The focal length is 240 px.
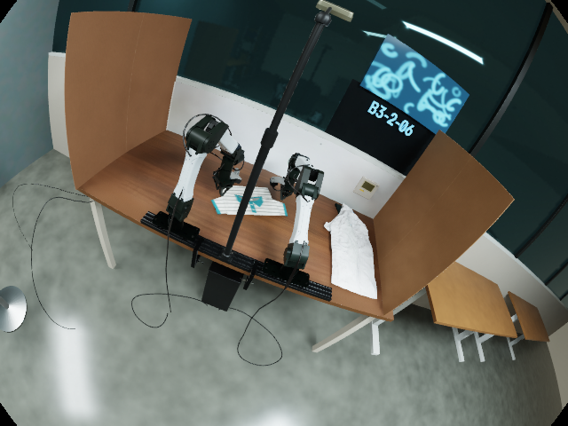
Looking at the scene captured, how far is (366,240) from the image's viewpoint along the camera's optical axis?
4.517 ft

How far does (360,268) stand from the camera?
1168 millimetres

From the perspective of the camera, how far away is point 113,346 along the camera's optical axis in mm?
969

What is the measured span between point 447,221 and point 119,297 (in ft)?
6.185

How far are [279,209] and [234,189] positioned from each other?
0.869 ft

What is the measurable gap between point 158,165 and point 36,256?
4.154 ft

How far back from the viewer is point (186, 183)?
2.514ft

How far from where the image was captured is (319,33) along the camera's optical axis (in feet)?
1.292

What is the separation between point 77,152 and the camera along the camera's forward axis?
0.727 meters

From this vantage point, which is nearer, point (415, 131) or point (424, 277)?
point (424, 277)

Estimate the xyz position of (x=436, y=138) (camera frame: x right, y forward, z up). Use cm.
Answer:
(91.0, 115.3, 44.8)

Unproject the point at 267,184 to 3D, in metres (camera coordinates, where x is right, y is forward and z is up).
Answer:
(-0.100, 1.421, 0.175)

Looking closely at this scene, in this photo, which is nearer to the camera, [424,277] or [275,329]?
[424,277]

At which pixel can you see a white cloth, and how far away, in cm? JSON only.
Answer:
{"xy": [361, 272], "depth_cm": 115.1}

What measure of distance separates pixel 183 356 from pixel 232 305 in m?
0.504

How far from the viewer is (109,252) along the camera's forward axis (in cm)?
120.8

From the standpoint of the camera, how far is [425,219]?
3.316ft
